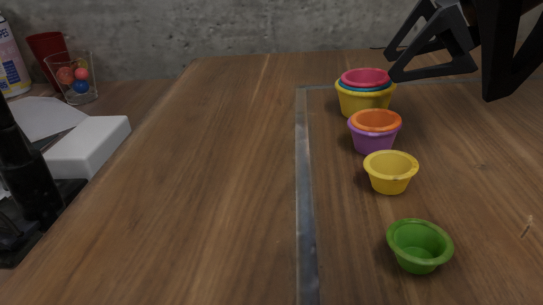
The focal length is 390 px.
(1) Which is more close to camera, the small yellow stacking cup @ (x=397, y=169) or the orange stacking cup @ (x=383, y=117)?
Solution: The small yellow stacking cup is closer.
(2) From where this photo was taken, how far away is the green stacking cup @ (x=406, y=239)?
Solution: 33.4 cm or so.
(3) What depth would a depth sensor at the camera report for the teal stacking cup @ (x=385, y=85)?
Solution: Somewhere near 53.2 cm.
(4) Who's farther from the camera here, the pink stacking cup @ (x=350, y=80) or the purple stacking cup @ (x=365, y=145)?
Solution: the pink stacking cup
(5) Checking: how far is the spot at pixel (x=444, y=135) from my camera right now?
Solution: Around 50.7 cm.
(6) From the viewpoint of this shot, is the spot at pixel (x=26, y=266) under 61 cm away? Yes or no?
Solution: Yes
